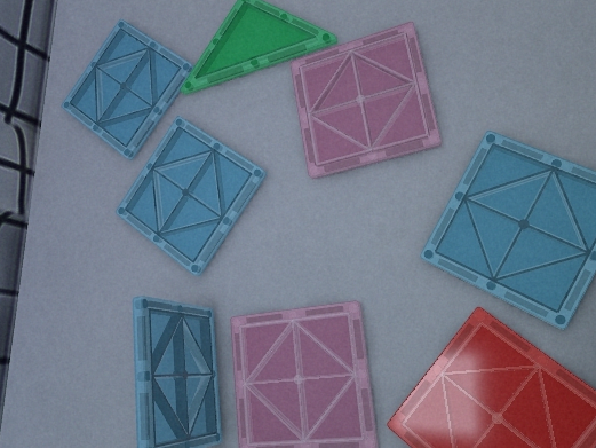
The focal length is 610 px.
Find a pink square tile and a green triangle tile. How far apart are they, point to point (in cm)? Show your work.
Pink square tile: pixel (374, 112), depth ≈ 34.0 cm
Green triangle tile: pixel (256, 41), depth ≈ 37.9 cm
Difference across the image ≈ 8.3 cm
Depth difference = 37.9 - 34.0 = 3.9 cm
Straight-line distance = √(difference across the image² + depth difference²) = √(8.3² + 3.9²) = 9.2 cm
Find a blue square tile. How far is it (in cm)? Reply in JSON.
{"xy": [175, 407], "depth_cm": 30.0}
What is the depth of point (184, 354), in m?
0.317
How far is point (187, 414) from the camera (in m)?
0.309
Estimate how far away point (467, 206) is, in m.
0.310
